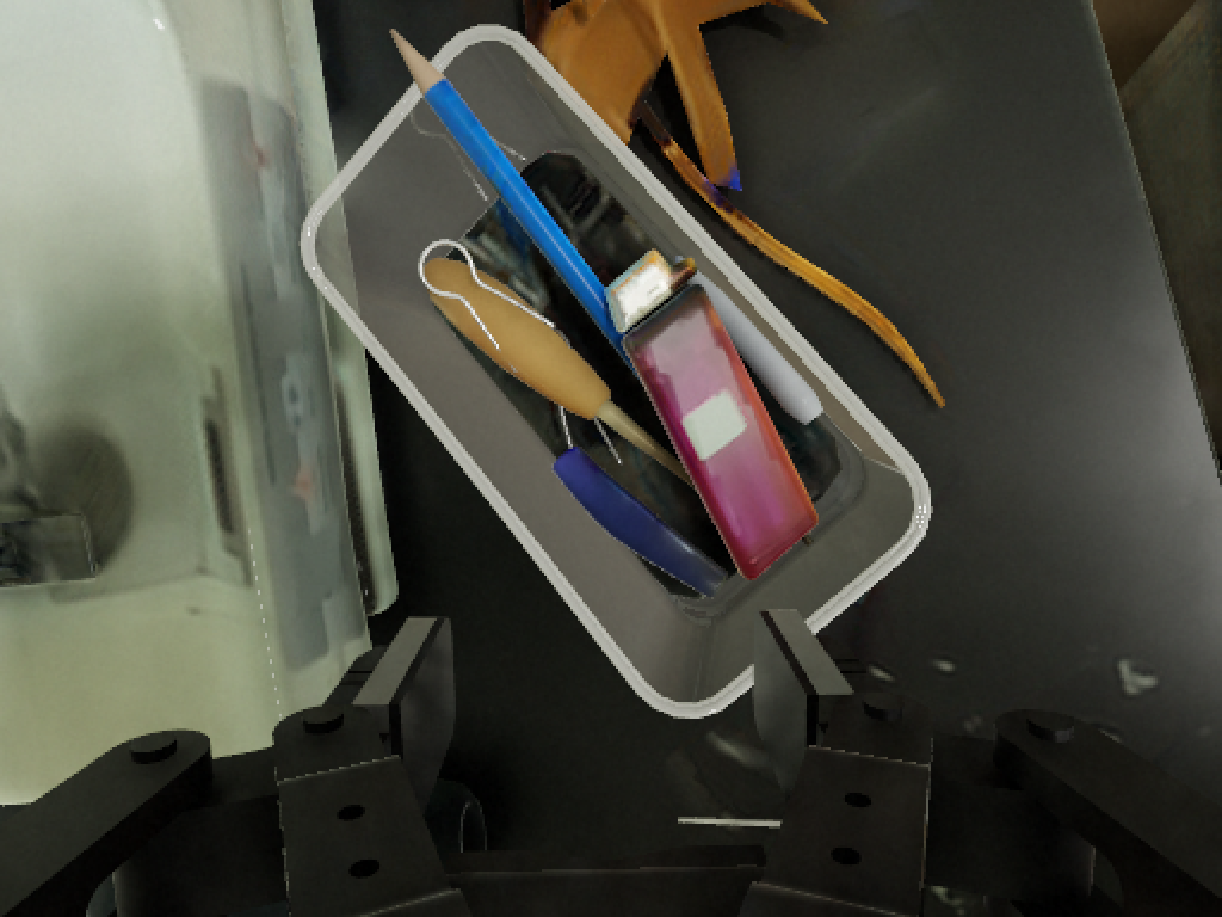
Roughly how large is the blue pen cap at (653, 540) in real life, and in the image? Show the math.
True size ≈ 5.5 cm
Edge pixels: (557, 458), (715, 593)
Size in the image = sqrt((715 - 557)^2 + (593 - 458)^2) = 208 px
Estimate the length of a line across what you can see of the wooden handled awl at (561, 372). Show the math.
True size ≈ 1.5 cm
Edge pixels: (544, 396), (577, 352)
Size in the image = sqrt((577 - 544)^2 + (396 - 352)^2) = 55 px
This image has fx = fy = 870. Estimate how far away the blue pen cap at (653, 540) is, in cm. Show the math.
Distance from the camera = focal length * true size / size in the image = 870 * 5.5 / 208 = 23.0 cm
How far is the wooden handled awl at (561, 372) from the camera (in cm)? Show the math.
Distance from the camera = focal length * true size / size in the image = 870 * 1.5 / 55 = 23.7 cm
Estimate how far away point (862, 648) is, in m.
0.240
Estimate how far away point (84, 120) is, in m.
0.202
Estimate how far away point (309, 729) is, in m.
0.106
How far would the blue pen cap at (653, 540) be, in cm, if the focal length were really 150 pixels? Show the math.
Distance from the camera = focal length * true size / size in the image = 150 * 5.5 / 208 = 4.0 cm
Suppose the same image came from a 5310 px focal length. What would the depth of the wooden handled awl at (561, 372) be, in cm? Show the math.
Distance from the camera = focal length * true size / size in the image = 5310 * 1.5 / 55 = 144.8 cm
